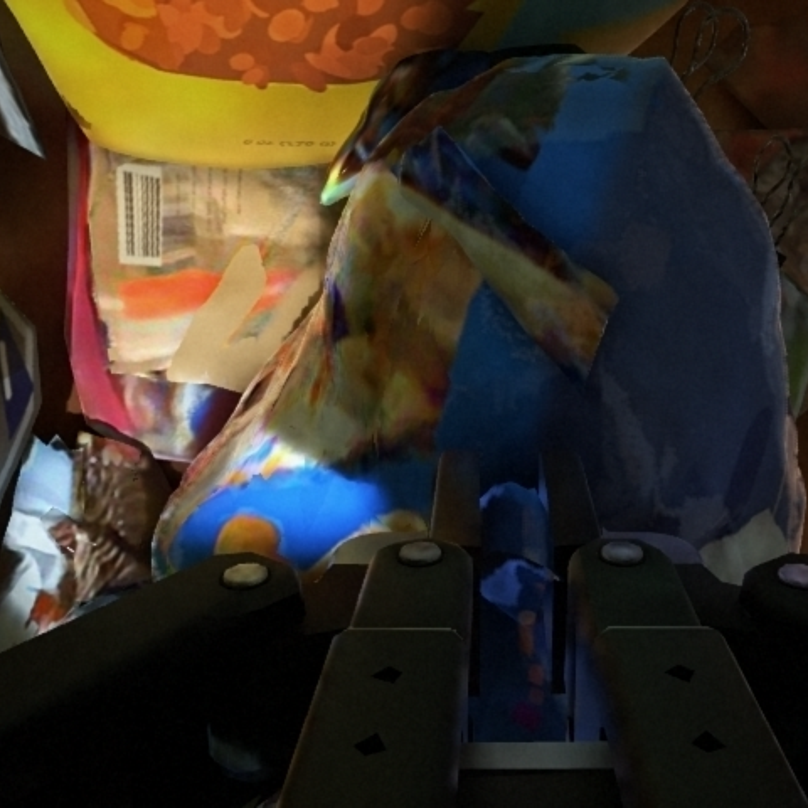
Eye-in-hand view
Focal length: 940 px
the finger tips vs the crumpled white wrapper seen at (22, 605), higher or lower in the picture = higher
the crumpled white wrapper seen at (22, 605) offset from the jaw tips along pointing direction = 79 mm
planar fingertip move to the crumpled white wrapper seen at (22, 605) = 125 mm left, then 61 mm down
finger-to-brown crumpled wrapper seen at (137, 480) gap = 154 mm
